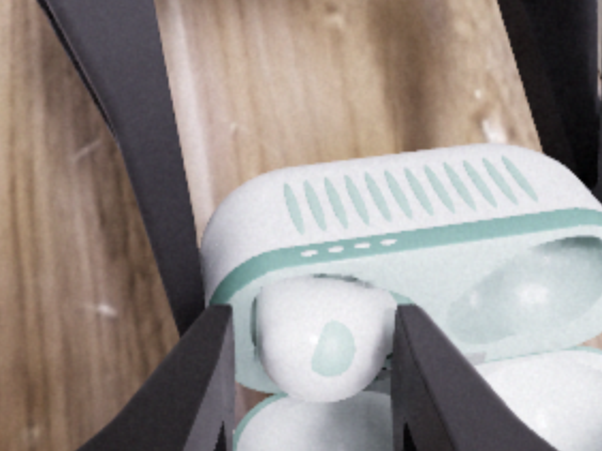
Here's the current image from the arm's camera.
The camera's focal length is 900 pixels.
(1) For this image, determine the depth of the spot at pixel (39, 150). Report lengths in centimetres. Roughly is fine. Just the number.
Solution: 22
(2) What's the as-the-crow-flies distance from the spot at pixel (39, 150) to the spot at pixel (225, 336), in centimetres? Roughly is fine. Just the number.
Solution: 13
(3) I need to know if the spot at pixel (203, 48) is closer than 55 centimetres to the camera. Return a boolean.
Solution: true
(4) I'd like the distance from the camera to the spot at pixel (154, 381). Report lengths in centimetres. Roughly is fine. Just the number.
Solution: 9
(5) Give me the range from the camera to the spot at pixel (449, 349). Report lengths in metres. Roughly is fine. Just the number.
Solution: 0.10
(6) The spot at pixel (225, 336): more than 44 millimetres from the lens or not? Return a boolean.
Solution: true
